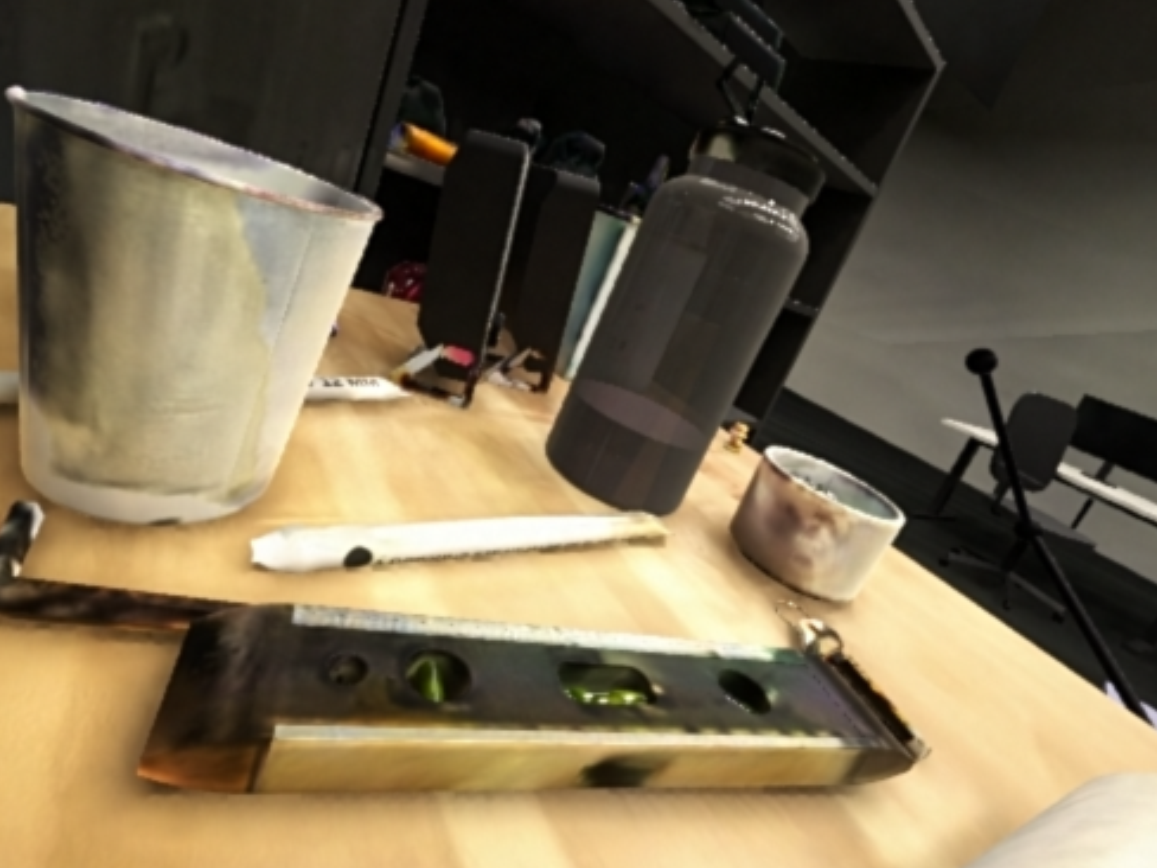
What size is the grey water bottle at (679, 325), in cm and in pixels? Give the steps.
True size ~ 18.9 cm
Endpoints: (594, 497), (757, 170)
Apparent size = sqrt((757 - 594)**2 + (497 - 170)**2) = 365 px
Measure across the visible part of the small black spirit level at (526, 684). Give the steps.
True size ~ 4.5 cm
Endpoints: (526, 624), (526, 789)
Apparent size = 789 - 624 = 165 px
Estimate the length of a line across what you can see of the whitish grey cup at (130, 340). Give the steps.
True size ~ 14.4 cm
Endpoints: (73, 512), (200, 133)
Apparent size = sqrt((200 - 73)**2 + (512 - 133)**2) = 400 px
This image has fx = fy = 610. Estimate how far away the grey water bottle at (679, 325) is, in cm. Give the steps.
Depth = focal length * true size / apparent size = 610 * 18.9 / 365 = 31.6 cm
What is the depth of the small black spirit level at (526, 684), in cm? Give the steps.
Depth = focal length * true size / apparent size = 610 * 4.5 / 165 = 16.6 cm
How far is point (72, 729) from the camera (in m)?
0.14
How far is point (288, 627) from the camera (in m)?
0.16
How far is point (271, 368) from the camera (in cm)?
19.4
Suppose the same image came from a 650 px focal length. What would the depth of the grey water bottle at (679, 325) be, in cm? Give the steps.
Depth = focal length * true size / apparent size = 650 * 18.9 / 365 = 33.7 cm
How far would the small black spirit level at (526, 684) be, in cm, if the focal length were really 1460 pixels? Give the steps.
Depth = focal length * true size / apparent size = 1460 * 4.5 / 165 = 39.8 cm
